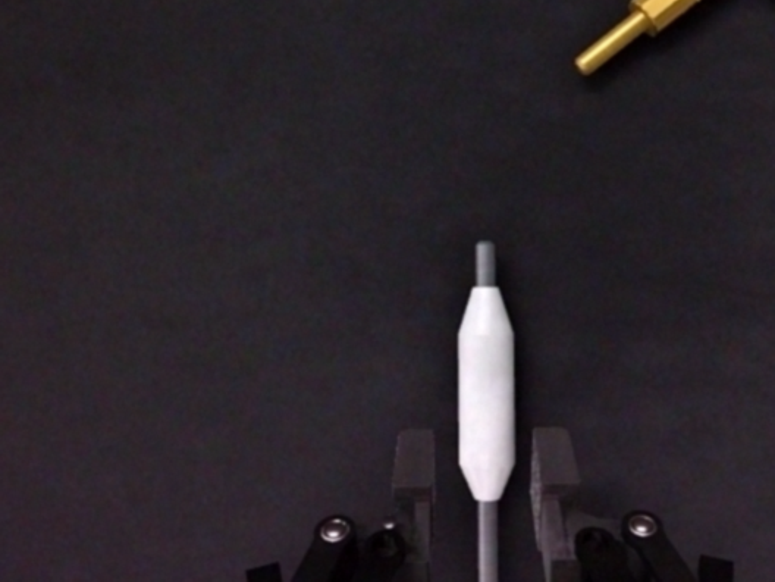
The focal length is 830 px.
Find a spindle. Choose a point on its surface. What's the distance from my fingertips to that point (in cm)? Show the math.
Where the fingertips would meet: at (483, 465), depth ~ 18.0 cm
Spindle: at (493, 437), depth ~ 18.9 cm
Ahead = object depth - fingertip depth = 18.9 - 18.0 = 0.9 cm
Right of the fingertips ~ 0.3 cm
Down from the fingertips ~ -0.4 cm
Straight-line distance = sqrt(ahead**2 + right**2 + down**2) = sqrt(0.9**2 + 0.3**2 + (-0.4)**2) = 1.0 cm
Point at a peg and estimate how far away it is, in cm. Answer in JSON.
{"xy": [667, 9], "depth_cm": 20.0}
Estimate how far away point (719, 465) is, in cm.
20.3
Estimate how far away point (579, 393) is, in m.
0.203
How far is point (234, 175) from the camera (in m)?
0.206
